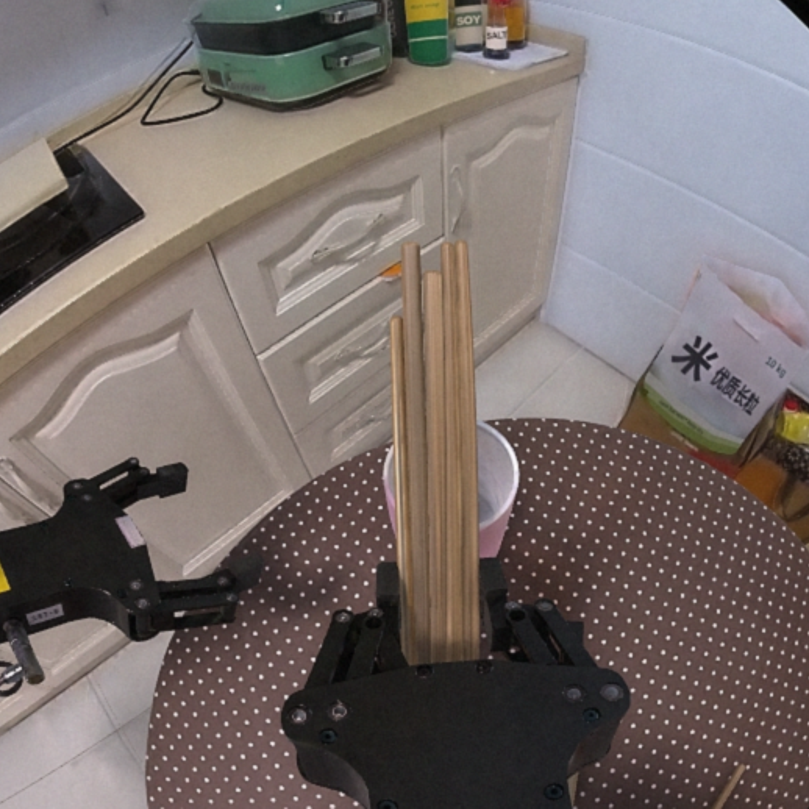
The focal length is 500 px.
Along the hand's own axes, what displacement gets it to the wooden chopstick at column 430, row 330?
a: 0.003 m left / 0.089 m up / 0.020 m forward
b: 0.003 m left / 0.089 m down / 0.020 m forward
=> a
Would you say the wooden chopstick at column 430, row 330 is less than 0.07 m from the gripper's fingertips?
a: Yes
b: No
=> b
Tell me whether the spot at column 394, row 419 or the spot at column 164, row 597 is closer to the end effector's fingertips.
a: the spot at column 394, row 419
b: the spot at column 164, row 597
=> a
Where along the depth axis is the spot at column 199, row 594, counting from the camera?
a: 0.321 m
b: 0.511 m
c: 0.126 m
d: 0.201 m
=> d
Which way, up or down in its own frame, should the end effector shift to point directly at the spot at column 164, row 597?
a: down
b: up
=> a
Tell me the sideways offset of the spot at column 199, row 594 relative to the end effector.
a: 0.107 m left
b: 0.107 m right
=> a
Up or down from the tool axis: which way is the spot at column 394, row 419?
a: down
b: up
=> b
